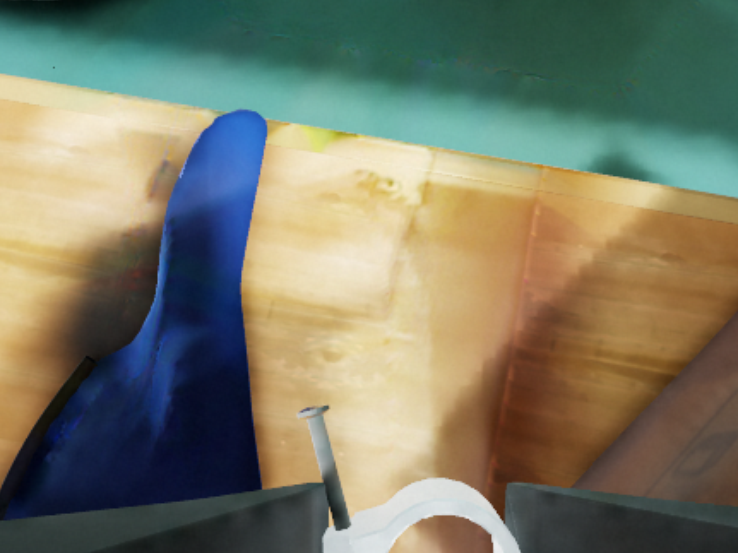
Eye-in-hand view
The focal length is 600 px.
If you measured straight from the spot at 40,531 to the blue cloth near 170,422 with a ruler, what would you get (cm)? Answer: Approx. 19.9 cm.
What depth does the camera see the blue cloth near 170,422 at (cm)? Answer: Approx. 21.6 cm.
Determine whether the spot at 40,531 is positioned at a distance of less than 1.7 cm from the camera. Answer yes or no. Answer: No.
